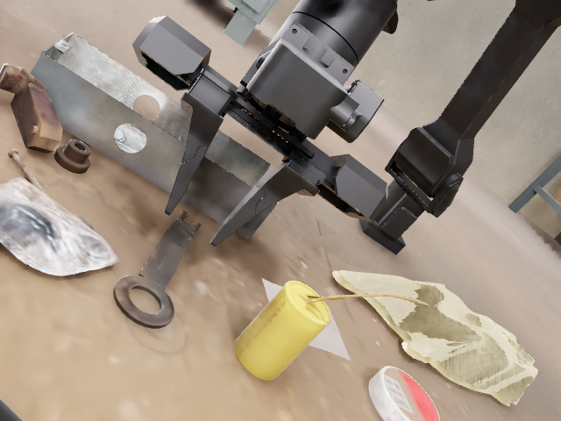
1. I'd like the distance from the camera to the dark flanged bushing at 65,157. Don't use digits.
thirty-eight centimetres
2. between the surface at 37,45 and the yellow capacitor at 284,317 which is further from camera
the surface at 37,45
3. Say the depth of the surface at 513,362. Don't use digits.
fifty-five centimetres
4. Give me the depth of the rusty metal block at 42,120. Don't use digits.
thirty-six centimetres
